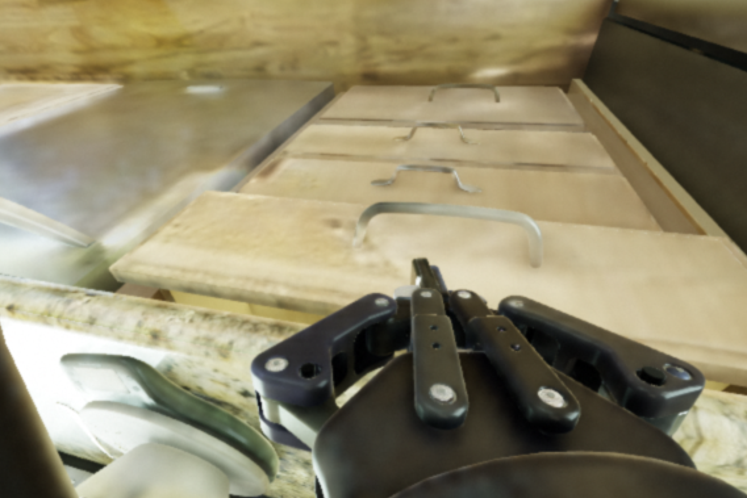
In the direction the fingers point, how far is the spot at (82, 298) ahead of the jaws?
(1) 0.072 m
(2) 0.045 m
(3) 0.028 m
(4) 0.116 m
(2)
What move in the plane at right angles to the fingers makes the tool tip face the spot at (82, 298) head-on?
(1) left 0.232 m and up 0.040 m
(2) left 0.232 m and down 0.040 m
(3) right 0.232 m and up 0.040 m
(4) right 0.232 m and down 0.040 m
(2)
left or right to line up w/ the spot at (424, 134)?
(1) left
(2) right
(2)
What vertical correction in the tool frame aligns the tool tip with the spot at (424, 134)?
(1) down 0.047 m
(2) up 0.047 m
(2)
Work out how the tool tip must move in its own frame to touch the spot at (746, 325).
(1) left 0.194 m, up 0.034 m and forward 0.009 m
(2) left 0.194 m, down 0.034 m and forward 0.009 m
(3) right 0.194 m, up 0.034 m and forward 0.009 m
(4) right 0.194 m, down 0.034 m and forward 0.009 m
(4)
